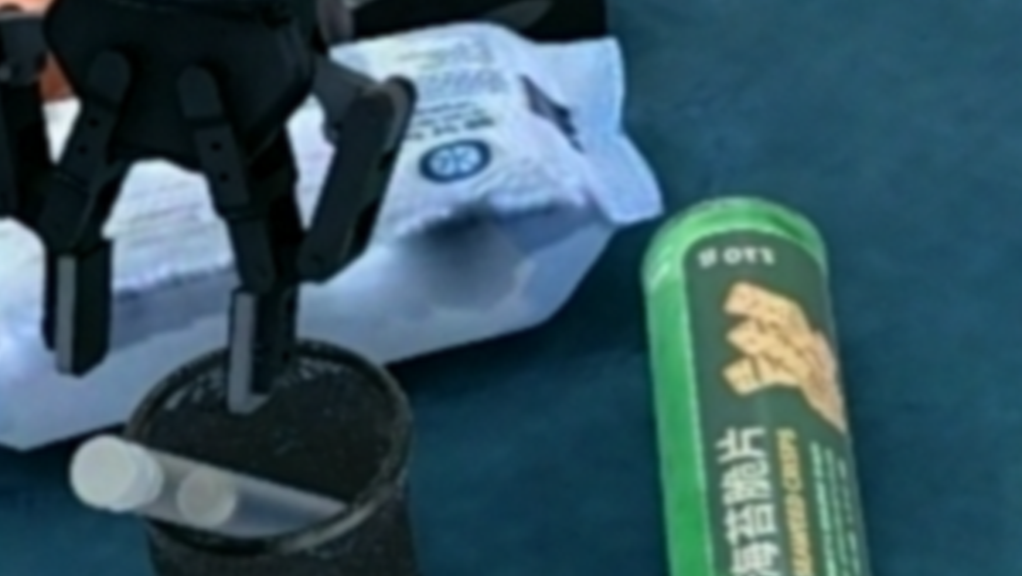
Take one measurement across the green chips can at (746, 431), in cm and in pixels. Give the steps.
Physical size ~ 6.2 cm
Endpoints: (657, 440), (847, 421)
Size in the image = sqrt((847 - 657)**2 + (440 - 421)**2) = 191 px
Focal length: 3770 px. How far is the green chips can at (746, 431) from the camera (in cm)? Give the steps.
Depth = focal length * physical size / size in the image = 3770 * 6.2 / 191 = 122.4 cm
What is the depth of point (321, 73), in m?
1.058
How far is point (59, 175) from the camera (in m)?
1.079
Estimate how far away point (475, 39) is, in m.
1.350
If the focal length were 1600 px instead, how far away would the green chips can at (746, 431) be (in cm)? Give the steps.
Depth = focal length * physical size / size in the image = 1600 * 6.2 / 191 = 51.9 cm
